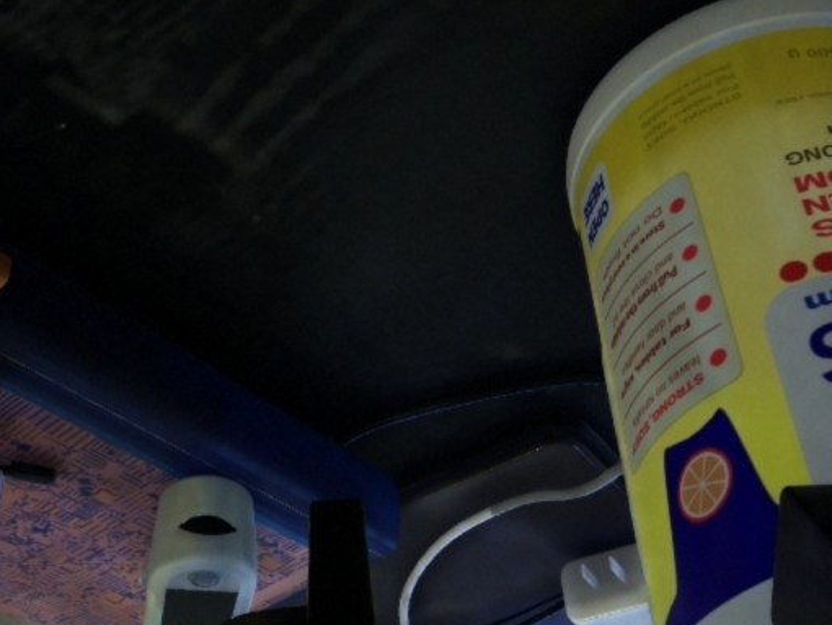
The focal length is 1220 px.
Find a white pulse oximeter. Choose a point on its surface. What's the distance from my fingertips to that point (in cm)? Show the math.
Where the fingertips would meet: pixel (562, 542), depth ≈ 17.1 cm
White pulse oximeter: pixel (198, 511), depth ≈ 40.0 cm
Ahead = object depth - fingertip depth = 40.0 - 17.1 = 22.9 cm
Right of the fingertips ≈ -7.2 cm
Down from the fingertips ≈ 2.1 cm
Total distance = sqrt(ahead^2 + right^2 + down^2) = sqrt(22.9^2 + (-7.2)^2 + 2.1^2) = 24.1 cm
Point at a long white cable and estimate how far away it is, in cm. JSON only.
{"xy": [596, 482], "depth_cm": 44.4}
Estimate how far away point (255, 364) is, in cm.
44.6
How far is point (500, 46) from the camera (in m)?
0.337
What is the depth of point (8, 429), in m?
0.391
